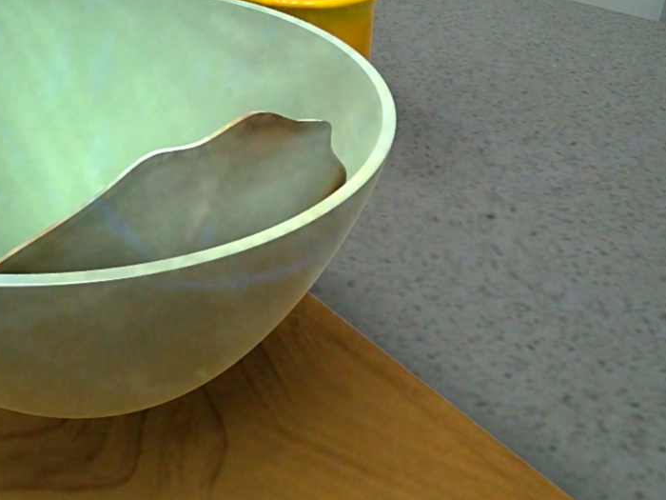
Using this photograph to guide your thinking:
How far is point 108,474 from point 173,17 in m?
0.122

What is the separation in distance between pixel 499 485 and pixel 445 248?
0.435ft

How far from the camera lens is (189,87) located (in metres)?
0.241

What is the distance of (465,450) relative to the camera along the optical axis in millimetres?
224

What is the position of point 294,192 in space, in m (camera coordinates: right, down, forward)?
(-0.008, -0.012, 0.173)

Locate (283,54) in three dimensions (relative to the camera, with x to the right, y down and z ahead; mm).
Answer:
(-13, -52, 227)

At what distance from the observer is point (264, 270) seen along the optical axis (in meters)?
0.148

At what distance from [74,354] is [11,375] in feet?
0.047

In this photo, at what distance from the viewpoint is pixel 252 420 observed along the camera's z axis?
0.230m

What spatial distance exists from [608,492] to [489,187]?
0.555ft

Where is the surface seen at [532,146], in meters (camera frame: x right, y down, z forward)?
(0.097, -0.051, 0.410)

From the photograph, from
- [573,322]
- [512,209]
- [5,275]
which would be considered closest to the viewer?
[5,275]

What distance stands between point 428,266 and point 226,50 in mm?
124

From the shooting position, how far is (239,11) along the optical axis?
0.758 feet

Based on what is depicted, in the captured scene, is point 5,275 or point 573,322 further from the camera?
point 573,322

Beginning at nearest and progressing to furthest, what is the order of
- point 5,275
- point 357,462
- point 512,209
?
point 5,275 < point 357,462 < point 512,209

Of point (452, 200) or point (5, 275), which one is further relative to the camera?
point (452, 200)

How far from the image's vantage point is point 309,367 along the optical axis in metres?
0.248

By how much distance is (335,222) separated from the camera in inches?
6.16

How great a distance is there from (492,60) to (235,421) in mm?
336

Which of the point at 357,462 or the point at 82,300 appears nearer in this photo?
the point at 82,300

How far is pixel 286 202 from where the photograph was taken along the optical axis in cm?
17.4

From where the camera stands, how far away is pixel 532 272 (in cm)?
32.1
